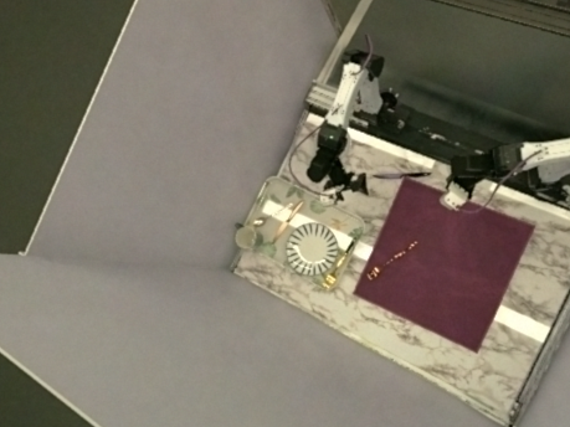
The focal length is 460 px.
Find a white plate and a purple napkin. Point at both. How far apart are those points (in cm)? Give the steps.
White plate: at (308, 248), depth ≈ 176.0 cm
Purple napkin: at (466, 255), depth ≈ 160.3 cm
Difference in the image plane ≈ 55.5 cm
Depth difference = 176.0 - 160.3 = 15.7 cm
Straight-line distance = sqrt(difference in the image plane^2 + depth difference^2) = sqrt(55.5^2 + 15.7^2) = 57.7 cm
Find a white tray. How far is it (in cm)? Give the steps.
Pixel: (312, 211)
Opposite edges: (252, 208), (351, 257)
Size in the image = sqrt((351 - 252)^2 + (257 - 208)^2) = 110 px
True size ≈ 45.2 cm
Depth = focal length * true size / size in the image = 460 * 45.2 / 110 = 189.0 cm
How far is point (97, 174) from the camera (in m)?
1.064
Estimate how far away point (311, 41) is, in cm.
168.1
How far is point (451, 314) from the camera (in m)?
1.600
